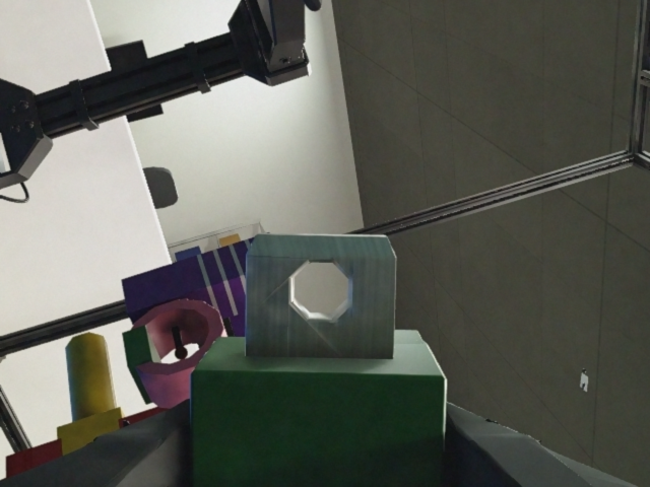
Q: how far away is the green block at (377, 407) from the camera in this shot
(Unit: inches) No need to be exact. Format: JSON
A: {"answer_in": 5}
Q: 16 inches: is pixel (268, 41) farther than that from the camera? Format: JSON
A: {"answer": true}
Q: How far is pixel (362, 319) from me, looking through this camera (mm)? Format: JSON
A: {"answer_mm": 145}
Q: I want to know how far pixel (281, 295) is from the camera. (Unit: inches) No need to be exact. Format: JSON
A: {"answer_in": 6}
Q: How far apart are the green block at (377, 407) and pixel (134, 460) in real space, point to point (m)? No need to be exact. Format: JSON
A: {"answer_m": 0.04}
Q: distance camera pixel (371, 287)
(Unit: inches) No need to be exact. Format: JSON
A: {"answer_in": 6}
